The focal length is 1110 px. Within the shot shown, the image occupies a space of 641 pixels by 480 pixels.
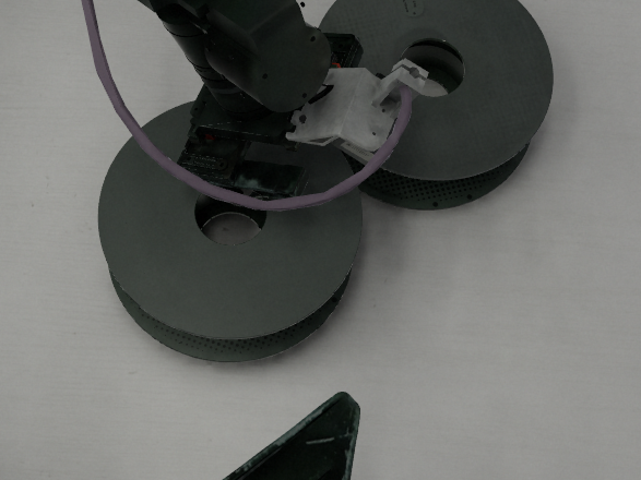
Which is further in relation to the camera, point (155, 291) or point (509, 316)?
point (509, 316)

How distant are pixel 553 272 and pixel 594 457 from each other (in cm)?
15.5

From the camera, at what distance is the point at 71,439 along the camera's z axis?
0.858 m

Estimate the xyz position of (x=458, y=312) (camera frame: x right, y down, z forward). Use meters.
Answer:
(0.113, 0.060, 0.913)

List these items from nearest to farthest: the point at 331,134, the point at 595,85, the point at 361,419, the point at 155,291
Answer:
the point at 331,134
the point at 155,291
the point at 361,419
the point at 595,85

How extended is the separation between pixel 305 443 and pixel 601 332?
48.8 centimetres

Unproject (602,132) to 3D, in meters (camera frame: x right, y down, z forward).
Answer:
(0.247, -0.094, 0.979)

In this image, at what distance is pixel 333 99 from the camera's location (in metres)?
0.745

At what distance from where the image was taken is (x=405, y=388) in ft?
2.913

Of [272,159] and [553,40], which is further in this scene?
[553,40]

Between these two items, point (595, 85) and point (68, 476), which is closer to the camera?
point (68, 476)

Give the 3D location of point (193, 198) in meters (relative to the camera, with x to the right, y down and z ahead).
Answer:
(-0.097, -0.032, 0.841)

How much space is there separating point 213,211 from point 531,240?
0.881ft

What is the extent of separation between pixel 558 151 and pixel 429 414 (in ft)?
0.860

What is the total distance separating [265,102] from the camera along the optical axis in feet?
2.163

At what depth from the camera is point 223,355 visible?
861 mm

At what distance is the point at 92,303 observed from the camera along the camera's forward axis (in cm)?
89.8

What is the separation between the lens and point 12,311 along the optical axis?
89.1 centimetres

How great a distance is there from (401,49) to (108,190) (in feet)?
0.887

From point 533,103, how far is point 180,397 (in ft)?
1.219

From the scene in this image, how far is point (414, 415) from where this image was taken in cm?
88.1

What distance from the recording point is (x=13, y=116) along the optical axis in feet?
3.125

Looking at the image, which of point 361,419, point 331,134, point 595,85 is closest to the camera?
point 331,134
